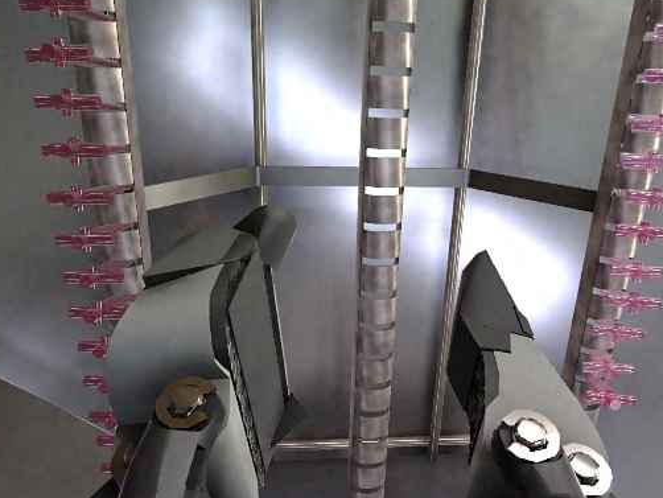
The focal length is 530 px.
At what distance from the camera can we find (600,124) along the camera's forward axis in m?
0.233

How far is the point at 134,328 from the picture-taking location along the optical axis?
0.279 feet

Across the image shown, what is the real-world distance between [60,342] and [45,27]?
13.7 cm

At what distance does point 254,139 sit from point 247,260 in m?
0.132

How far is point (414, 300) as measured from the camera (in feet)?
0.840

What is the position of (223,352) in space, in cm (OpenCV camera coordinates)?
(-1.7, 1.7, 8.6)

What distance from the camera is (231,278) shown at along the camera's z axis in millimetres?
92

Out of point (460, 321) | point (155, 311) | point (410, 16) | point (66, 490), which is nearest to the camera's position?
point (155, 311)

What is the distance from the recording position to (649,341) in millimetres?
273

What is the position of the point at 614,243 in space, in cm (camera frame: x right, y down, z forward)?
(9.9, -0.2, 18.3)

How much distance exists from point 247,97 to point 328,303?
3.93 inches

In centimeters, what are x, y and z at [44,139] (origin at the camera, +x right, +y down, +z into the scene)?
(-11.7, -4.5, 22.1)

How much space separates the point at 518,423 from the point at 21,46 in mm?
223

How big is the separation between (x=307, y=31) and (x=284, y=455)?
20.8cm

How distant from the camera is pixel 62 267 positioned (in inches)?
9.44

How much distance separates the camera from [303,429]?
0.277 metres

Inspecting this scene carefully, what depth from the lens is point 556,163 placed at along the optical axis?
23.8cm

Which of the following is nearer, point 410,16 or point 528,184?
point 410,16

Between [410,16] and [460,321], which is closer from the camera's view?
[460,321]

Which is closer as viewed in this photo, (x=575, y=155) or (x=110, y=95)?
(x=110, y=95)

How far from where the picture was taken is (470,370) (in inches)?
4.27

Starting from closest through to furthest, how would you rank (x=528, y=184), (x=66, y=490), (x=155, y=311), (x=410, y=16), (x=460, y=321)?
(x=155, y=311), (x=460, y=321), (x=410, y=16), (x=528, y=184), (x=66, y=490)

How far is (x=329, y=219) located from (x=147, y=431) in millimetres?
172
